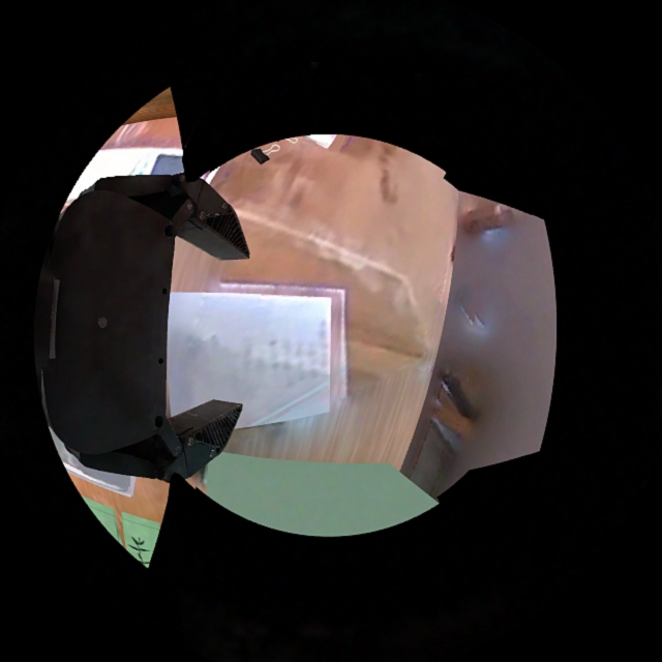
The depth gap between pixel (x=262, y=123) and the farther pixel (x=266, y=156) is 8 in.
The depth gap between pixel (x=161, y=299) and the farther pixel (x=413, y=508) is 5 in.
The depth gap between pixel (x=220, y=109) and the farther pixel (x=155, y=529) is 7 in.
Judging by eye, pixel (x=157, y=378) is 3 in from the camera.
